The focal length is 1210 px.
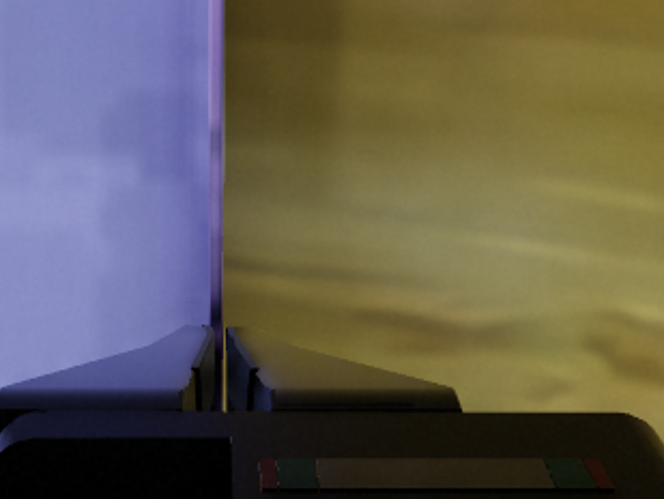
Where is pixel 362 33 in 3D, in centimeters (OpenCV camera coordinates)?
(0.7, -4.9, 27.5)

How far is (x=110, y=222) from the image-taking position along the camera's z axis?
0.705ft

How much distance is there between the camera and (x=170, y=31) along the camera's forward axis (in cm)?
19.8

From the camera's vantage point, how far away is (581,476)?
0.121 meters

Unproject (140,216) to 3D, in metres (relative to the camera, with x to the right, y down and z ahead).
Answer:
(-0.034, -0.006, 0.213)

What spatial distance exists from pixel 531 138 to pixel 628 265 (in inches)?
1.42

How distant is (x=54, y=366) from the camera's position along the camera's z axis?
23.0 cm

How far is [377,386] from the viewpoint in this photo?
137 millimetres

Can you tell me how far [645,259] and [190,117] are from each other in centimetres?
12.4

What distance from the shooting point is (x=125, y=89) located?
0.670ft

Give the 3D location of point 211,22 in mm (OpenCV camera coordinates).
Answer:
(-18, -35, 183)

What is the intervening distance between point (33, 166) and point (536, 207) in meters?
0.121

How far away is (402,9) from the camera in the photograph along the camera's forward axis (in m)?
0.272

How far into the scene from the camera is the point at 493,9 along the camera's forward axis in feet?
0.879

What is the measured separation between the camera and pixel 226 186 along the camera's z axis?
0.296 meters
